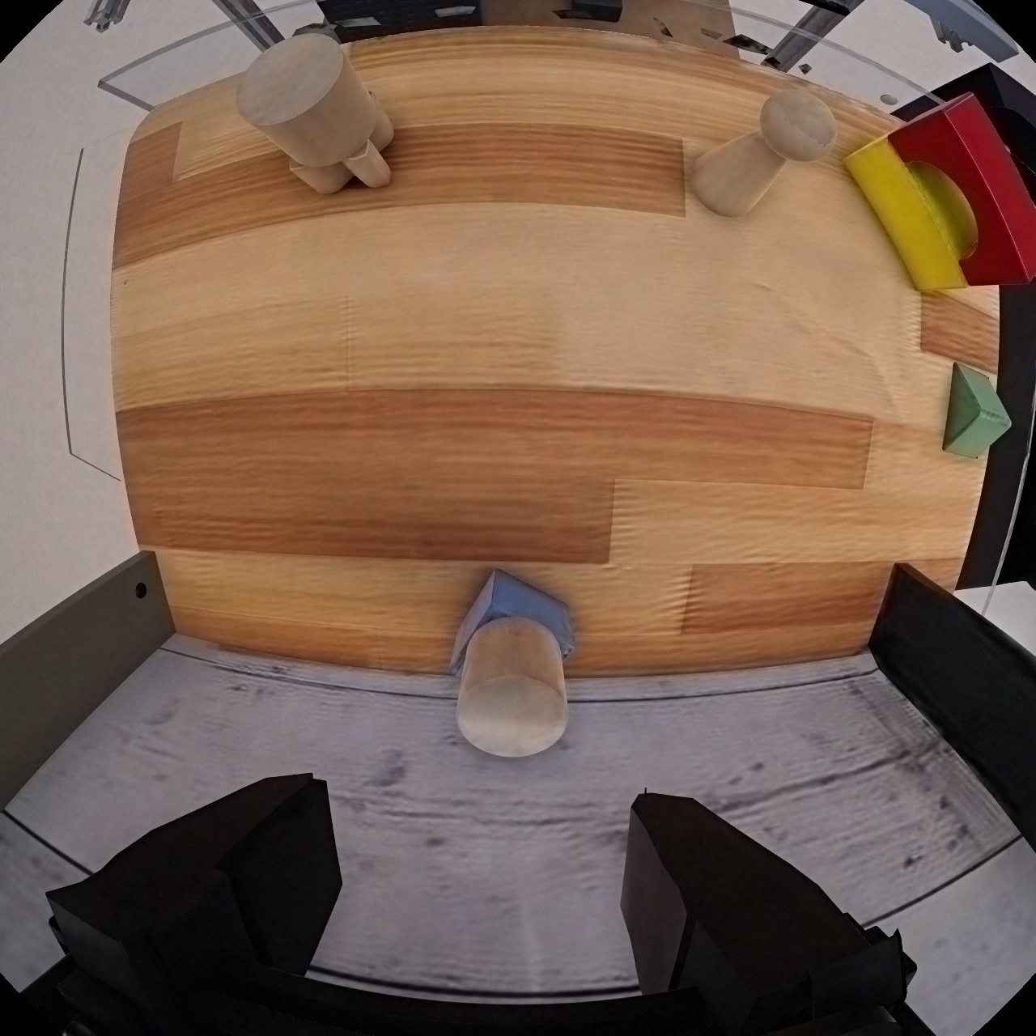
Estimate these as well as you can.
Query: How wide does the hand have to open to take the cylinder seen at (494,716)? Tell me briefly.
Result: Close to 0.03 m.
